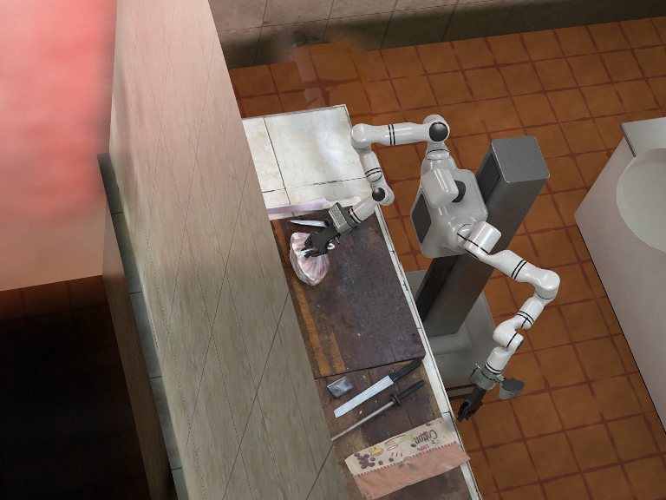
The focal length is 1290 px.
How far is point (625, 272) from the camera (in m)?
5.492
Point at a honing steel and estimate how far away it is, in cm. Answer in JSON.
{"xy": [407, 392], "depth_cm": 425.6}
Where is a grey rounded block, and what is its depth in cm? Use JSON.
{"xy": [335, 389], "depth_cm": 423.4}
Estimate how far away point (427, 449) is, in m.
4.206
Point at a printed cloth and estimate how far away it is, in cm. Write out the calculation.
Location: (420, 443)
Opposite edges: (355, 480), (455, 439)
Size in pixels = √((455 - 355)² + (480 - 439)²) = 108 px
Physical size ≈ 37.0 cm
Depth = focal length × physical size / size in pixels = 1290 × 37.0 / 108 = 441.9 cm
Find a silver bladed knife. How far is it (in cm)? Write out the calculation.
Location: (389, 377)
Opposite edges: (334, 413), (421, 360)
Size in pixels = √((421 - 334)² + (413 - 360)²) = 102 px
Physical size ≈ 35.6 cm
Depth = focal length × physical size / size in pixels = 1290 × 35.6 / 102 = 450.2 cm
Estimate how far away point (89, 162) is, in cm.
462.4
